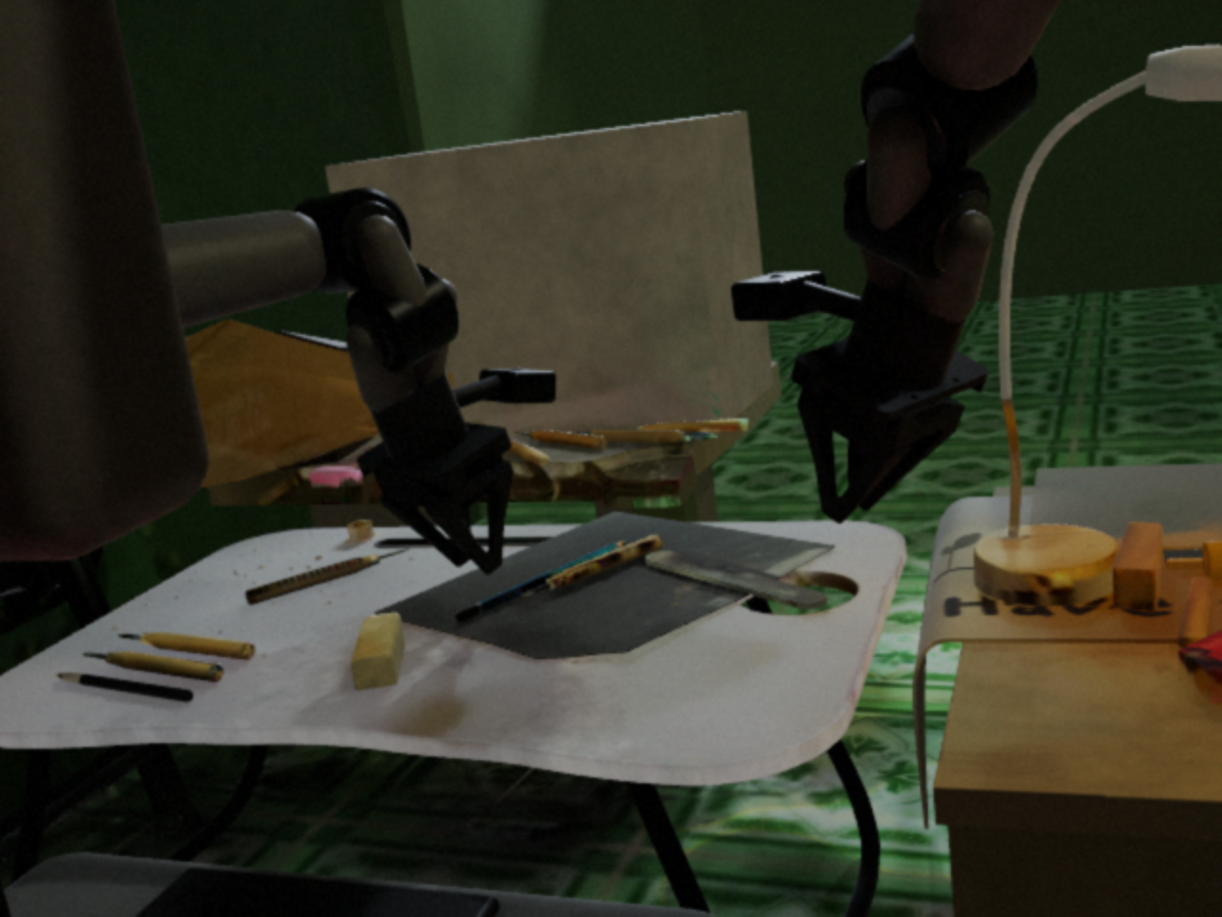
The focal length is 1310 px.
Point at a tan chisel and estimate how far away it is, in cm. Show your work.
Position in the image: (338, 572)
Edges: (246, 598), (408, 548)
Size in pixels = √((408 − 246)² + (598 − 548)²) = 170 px
True size ≈ 14.1 cm
Distance from the camera = focal length × true size / size in pixels = 1310 × 14.1 / 170 = 108.7 cm
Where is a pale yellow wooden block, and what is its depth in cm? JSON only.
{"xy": [371, 650], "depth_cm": 85.0}
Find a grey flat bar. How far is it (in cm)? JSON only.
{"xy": [724, 579], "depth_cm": 93.8}
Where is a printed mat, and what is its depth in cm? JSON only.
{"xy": [957, 616], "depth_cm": 88.5}
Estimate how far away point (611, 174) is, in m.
1.269
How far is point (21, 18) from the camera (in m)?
0.420
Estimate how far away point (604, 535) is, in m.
1.088
